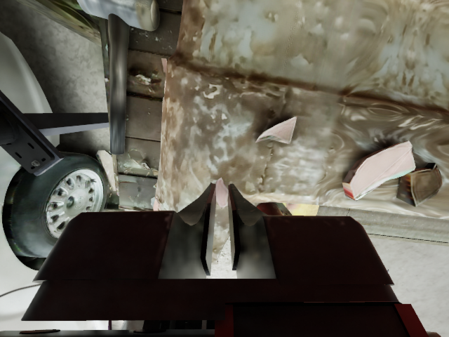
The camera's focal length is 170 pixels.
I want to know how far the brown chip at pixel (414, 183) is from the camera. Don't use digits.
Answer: Seven inches.
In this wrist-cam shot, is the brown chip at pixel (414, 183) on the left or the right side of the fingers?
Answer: Right.
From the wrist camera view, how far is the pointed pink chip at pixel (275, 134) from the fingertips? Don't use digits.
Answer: Three inches.
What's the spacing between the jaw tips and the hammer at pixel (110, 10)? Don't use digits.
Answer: Fourteen inches.
